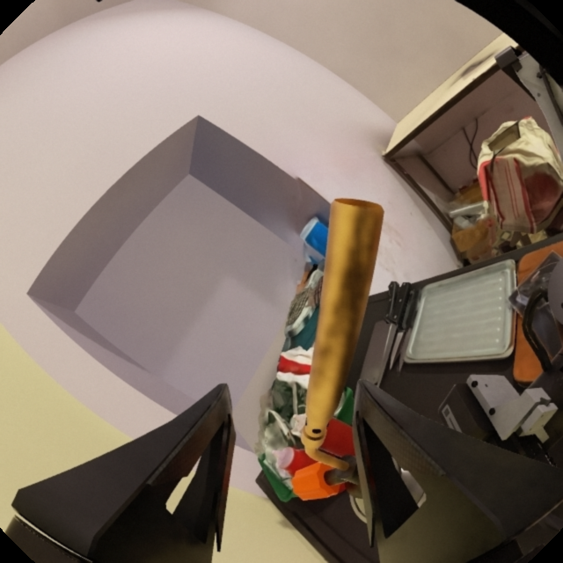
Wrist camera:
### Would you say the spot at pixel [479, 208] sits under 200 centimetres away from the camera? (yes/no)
Yes

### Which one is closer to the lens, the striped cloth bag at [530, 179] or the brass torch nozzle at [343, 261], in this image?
The brass torch nozzle

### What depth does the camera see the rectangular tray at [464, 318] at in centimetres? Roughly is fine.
34 centimetres

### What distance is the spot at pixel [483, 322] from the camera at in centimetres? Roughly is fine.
30 centimetres

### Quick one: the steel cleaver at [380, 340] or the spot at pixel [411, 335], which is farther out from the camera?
The steel cleaver at [380, 340]

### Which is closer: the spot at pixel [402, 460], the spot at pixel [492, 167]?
The spot at pixel [402, 460]

